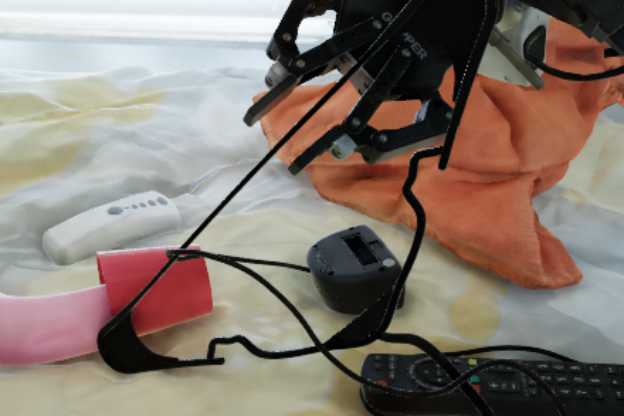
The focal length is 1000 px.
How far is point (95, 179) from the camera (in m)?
1.086
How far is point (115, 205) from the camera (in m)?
0.997
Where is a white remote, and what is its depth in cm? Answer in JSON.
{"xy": [125, 217], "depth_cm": 97.5}
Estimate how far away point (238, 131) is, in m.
1.269
